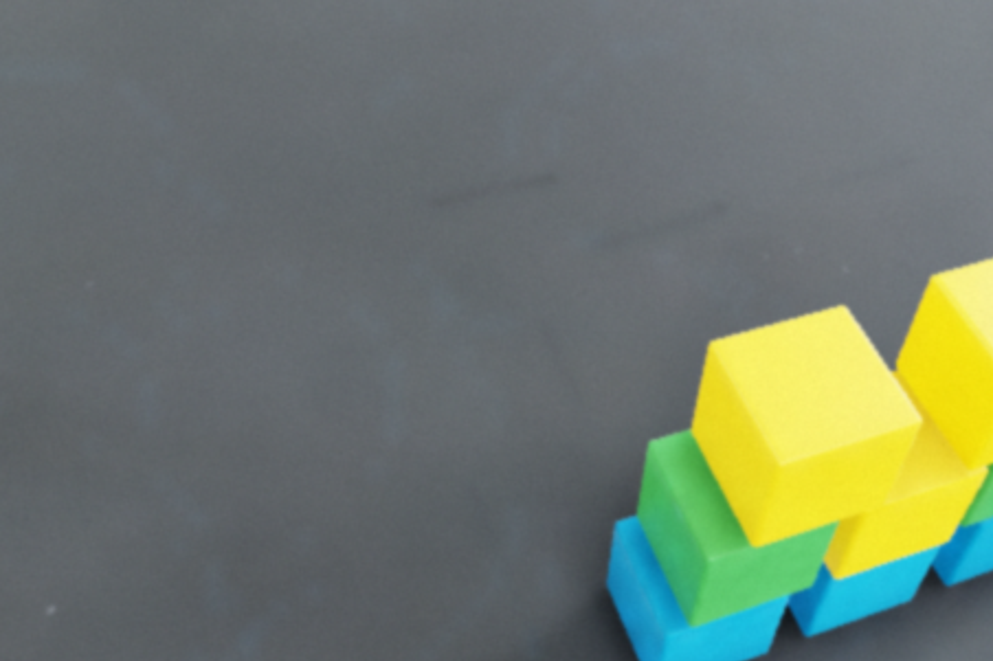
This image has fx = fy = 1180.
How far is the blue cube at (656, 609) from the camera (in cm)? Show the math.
Actual size ≈ 3.8 cm
Endpoints: (606, 583), (749, 658)
Size in the image = √((749 - 606)² + (658 - 583)²) = 161 px
Distance = focal length · actual size / size in the image = 1180 · 3.8 / 161 = 27.9 cm
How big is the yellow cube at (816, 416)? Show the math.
Actual size ≈ 4.2 cm
Endpoints: (704, 454), (901, 388)
Size in the image = √((901 - 704)² + (454 - 388)²) = 208 px
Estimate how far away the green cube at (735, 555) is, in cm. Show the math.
Actual size ≈ 3.9 cm
Endpoints: (639, 496), (794, 592)
Size in the image = √((794 - 639)² + (592 - 496)²) = 182 px
Distance = focal length · actual size / size in the image = 1180 · 3.9 / 182 = 25.3 cm
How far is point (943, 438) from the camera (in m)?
0.249
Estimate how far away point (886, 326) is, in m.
0.349
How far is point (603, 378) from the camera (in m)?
0.330
